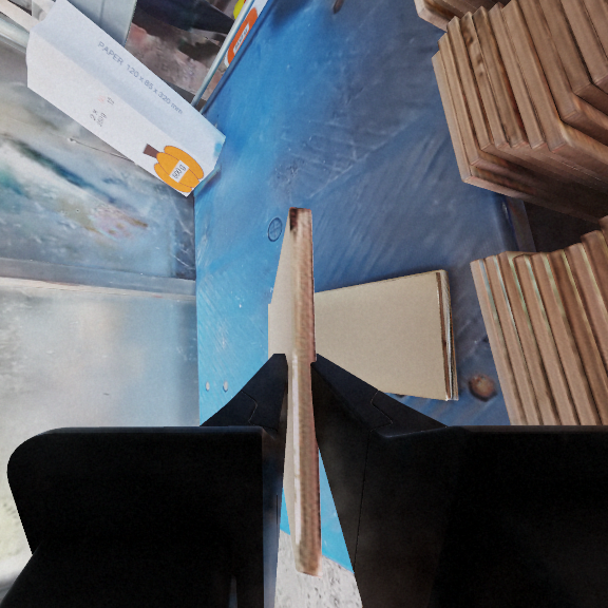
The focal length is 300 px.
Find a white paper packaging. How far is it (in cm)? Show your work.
Location: (150, 107)
Opposite edges: (72, 118), (127, 51)
Size in pixels = √((127 − 72)² + (118 − 51)²) = 87 px
Actual size ≈ 15.7 cm
Distance = focal length × actual size ÷ size in pixels = 300 × 15.7 ÷ 87 = 54.1 cm
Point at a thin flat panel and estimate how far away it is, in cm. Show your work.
Location: (306, 520)
Opposite edges: (289, 211), (299, 573)
Size in pixels = √((299 − 289)² + (573 − 211)²) = 362 px
Actual size ≈ 10.9 cm
Distance = focal length × actual size ÷ size in pixels = 300 × 10.9 ÷ 362 = 9.0 cm
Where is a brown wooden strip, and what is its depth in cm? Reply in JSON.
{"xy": [580, 338], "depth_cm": 16.6}
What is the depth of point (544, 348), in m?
0.18
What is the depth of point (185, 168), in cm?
62.4
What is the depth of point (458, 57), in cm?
21.8
